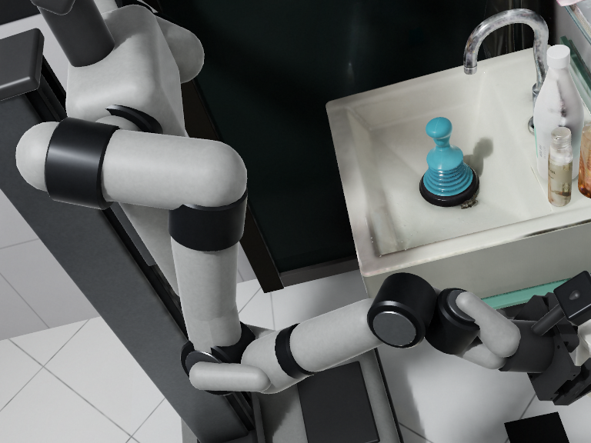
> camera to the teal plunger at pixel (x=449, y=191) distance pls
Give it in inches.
Somewhere near 48.9 in.
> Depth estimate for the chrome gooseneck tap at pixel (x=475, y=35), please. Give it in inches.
Approximately 42.0 in.
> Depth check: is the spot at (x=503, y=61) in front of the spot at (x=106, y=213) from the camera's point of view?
no
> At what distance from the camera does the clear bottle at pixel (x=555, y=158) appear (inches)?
Estimated at 40.6 in.
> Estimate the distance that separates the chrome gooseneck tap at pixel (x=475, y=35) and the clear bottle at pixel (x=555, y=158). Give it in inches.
About 8.1 in.
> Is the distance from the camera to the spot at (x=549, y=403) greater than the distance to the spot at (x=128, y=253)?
yes
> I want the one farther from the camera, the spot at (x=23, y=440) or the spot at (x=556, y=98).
The farther one is the spot at (x=23, y=440).
